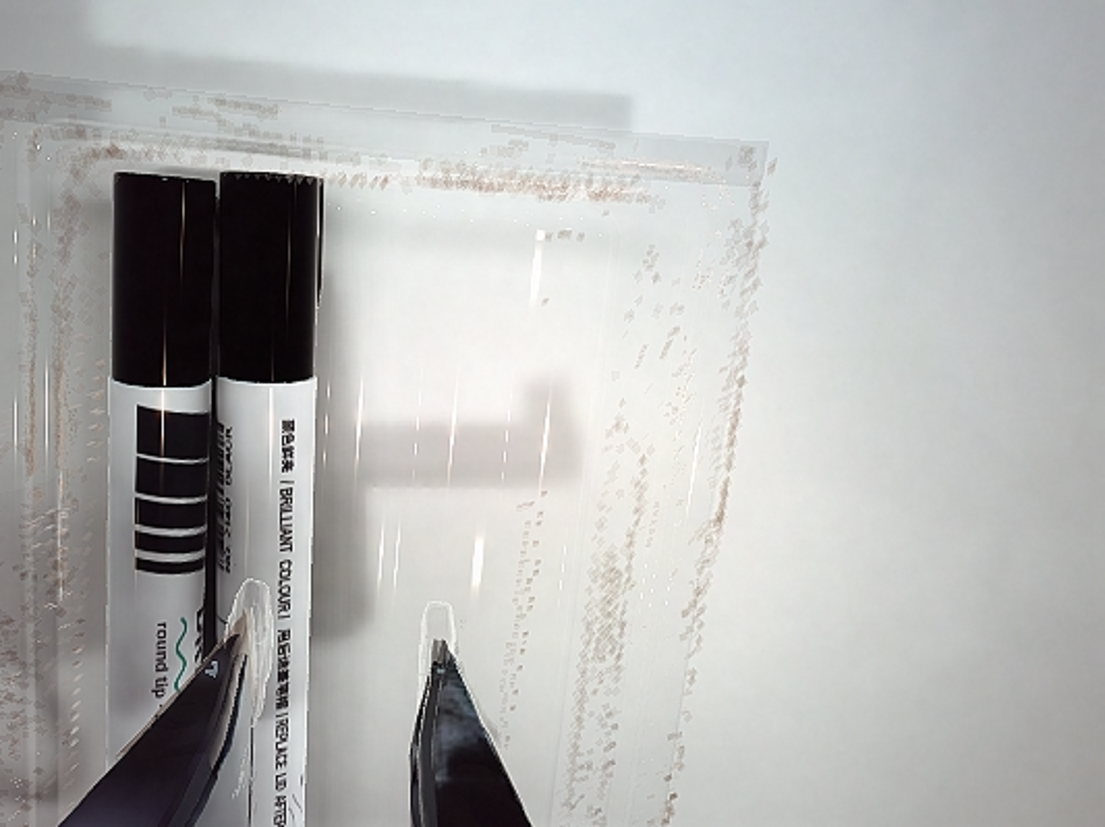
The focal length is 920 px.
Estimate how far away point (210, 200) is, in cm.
13.8
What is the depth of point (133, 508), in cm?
14.2
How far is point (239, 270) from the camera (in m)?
0.137
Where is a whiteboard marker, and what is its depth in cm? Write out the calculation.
Position in the image: (162, 583)
Opposite edges: (108, 575), (205, 575)
Apparent size = 205 - 108 = 97 px
Physical size ≈ 1.5 cm
Distance from the camera = focal length × physical size / apparent size = 920 × 1.5 / 97 = 14.2 cm
